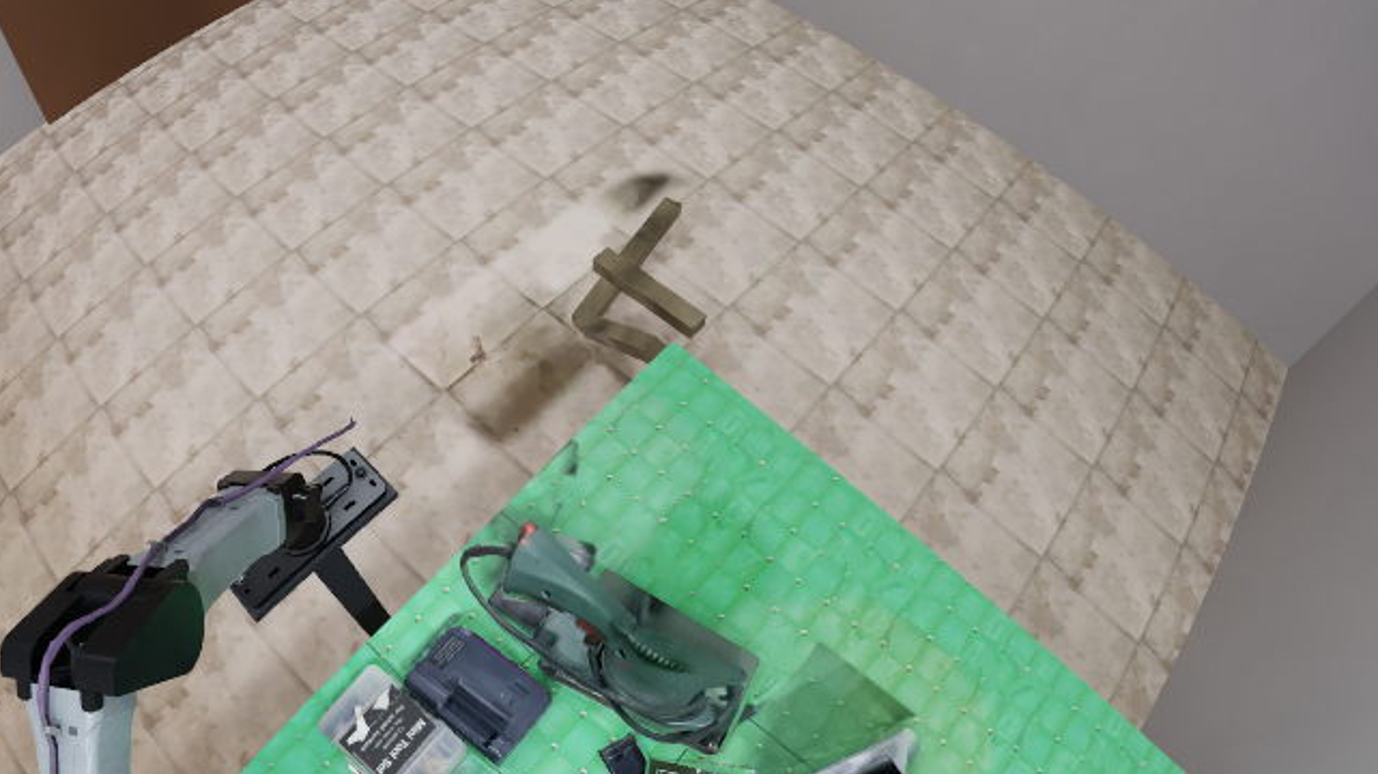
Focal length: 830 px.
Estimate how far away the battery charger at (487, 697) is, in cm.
79.8
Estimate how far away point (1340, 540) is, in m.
1.218
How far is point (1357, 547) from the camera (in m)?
1.139
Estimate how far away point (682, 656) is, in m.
0.694
